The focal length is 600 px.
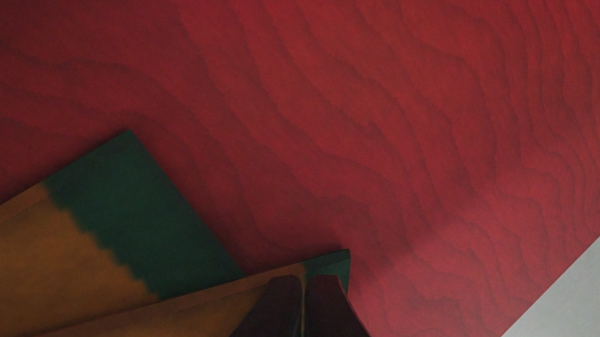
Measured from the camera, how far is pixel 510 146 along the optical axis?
148 millimetres

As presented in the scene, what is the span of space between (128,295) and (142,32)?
0.044 m

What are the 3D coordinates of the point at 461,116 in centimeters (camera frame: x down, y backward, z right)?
(-1.1, -13.1, 3.6)

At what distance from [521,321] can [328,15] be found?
1.246 ft

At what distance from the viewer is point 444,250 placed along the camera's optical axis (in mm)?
156

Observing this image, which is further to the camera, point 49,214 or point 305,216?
point 305,216

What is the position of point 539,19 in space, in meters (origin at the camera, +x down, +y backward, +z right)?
(-0.032, -0.128, 0.051)

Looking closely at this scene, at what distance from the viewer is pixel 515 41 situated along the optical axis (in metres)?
0.127

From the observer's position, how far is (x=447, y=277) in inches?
6.46

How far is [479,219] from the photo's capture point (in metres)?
0.158

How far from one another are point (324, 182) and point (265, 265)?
2.1 cm

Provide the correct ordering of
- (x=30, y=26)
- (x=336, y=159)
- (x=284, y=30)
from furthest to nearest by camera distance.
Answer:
(x=336, y=159) > (x=284, y=30) > (x=30, y=26)

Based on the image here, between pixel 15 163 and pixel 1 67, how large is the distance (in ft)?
0.047

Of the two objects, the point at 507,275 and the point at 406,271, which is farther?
the point at 507,275

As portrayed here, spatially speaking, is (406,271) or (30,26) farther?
(406,271)

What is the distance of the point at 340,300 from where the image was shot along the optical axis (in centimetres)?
10.4

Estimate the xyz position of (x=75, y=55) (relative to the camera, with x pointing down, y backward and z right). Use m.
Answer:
(-0.015, -0.080, -0.030)

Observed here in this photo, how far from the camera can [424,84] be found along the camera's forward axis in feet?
0.391

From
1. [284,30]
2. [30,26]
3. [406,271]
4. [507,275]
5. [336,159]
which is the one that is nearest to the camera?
[30,26]

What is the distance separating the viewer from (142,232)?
0.095 m

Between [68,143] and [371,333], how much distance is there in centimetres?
10.1

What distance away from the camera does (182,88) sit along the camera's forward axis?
0.298 ft
